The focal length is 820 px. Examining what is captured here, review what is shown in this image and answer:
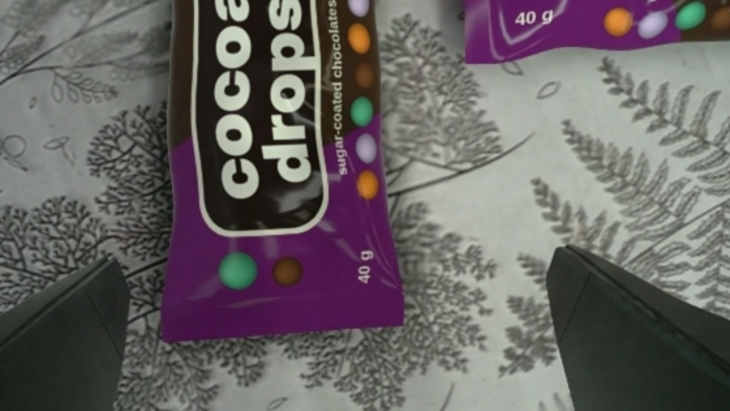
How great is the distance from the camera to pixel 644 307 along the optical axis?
11.2 cm

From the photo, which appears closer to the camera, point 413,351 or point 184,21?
point 184,21

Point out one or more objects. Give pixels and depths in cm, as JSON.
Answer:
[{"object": "purple candy bag", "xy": [313, 161], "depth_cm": 20.3}]

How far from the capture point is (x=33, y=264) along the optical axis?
21.9cm

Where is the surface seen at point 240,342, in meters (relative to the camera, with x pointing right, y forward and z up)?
(-0.034, 0.225, -0.038)

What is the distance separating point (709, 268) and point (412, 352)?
0.288 ft

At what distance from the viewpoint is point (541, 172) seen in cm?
22.8

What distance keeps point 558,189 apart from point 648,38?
0.153ft

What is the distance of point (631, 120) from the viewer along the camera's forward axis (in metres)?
0.229

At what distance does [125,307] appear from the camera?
0.499 ft

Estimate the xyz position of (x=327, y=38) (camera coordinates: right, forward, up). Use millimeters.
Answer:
(-9, 202, 41)

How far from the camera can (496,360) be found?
0.230 meters

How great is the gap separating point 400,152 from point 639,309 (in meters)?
0.119

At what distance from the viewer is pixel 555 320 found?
0.496 feet

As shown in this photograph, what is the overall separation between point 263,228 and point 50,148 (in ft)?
0.210

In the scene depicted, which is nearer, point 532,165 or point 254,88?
point 254,88

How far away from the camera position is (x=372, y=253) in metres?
0.213
